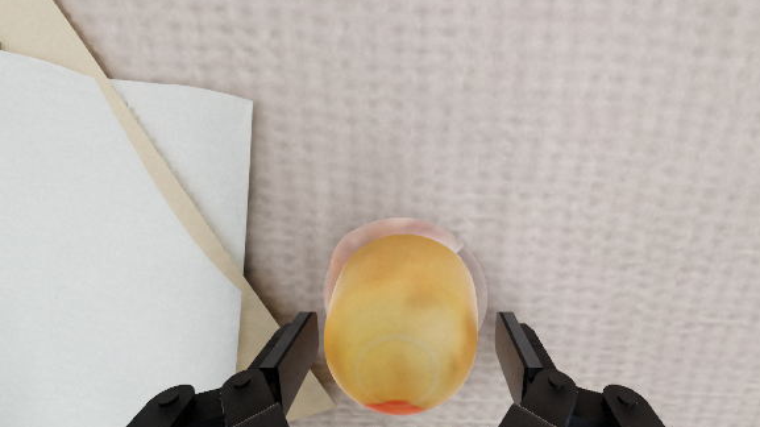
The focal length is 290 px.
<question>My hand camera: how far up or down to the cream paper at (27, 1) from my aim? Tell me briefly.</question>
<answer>Approximately 14.7 centimetres up.</answer>
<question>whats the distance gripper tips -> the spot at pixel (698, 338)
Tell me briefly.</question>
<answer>16.6 centimetres.</answer>
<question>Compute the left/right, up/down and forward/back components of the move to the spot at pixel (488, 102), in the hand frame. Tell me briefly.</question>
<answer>3.8 centimetres to the right, 10.6 centimetres up and 1.3 centimetres forward from the fingertips.</answer>
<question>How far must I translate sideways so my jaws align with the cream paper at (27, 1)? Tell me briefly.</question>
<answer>From here, 16.4 centimetres to the left.</answer>
